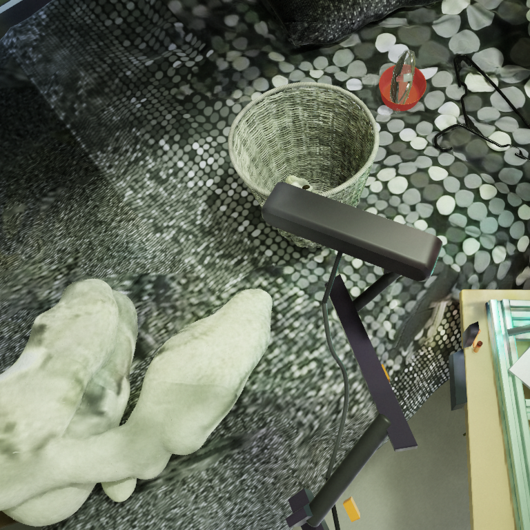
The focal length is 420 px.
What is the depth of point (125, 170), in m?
1.10
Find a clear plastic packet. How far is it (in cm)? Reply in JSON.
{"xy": [397, 96], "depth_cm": 107.7}
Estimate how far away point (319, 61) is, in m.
1.18
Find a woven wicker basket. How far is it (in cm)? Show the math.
Position in the image: (355, 186)
Endpoints: (227, 145), (378, 144)
Apparent span = √((378 − 227)² + (145 − 144)²) = 151 px
True span ≈ 27.9 cm
Depth = focal length × true span ÷ apparent span = 420 × 27.9 ÷ 151 = 77.6 cm
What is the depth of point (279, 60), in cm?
115.6
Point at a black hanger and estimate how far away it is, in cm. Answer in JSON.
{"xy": [470, 128], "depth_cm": 104.7}
